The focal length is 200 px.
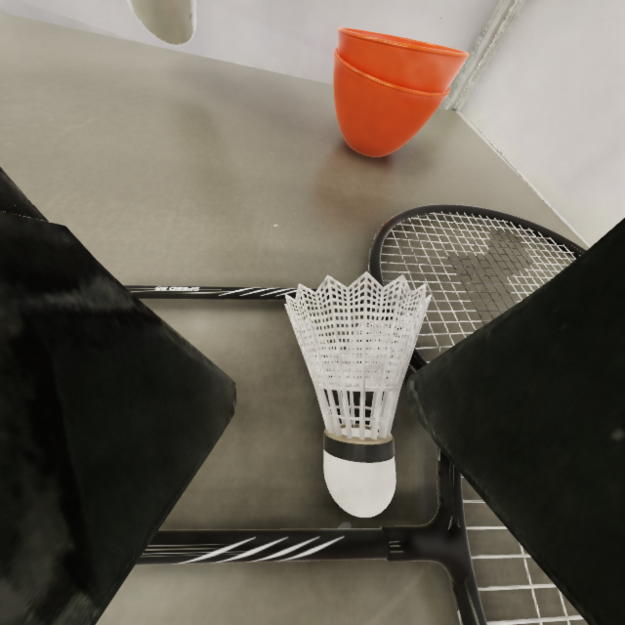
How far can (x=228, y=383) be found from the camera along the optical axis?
79 millimetres

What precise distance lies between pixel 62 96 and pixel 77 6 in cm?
26.9

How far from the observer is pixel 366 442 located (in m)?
0.070

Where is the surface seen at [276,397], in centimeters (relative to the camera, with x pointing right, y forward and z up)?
(-1.7, 9.8, -4.1)

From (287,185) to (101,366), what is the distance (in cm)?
19.4

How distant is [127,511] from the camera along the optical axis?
3.7cm

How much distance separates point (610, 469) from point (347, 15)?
0.558m

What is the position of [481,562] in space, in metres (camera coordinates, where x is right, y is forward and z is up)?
(0.069, 0.082, -0.102)

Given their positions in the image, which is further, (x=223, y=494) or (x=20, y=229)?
(x=223, y=494)

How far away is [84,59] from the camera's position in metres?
0.230

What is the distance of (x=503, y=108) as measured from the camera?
33.1 centimetres

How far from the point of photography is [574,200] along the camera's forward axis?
0.831ft

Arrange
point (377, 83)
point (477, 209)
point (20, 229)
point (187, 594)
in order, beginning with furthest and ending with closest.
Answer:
point (477, 209) → point (377, 83) → point (187, 594) → point (20, 229)

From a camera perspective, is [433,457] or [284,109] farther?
[284,109]

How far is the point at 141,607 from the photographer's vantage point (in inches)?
2.50

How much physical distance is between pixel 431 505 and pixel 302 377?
78 mm

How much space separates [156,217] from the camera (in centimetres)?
13.9
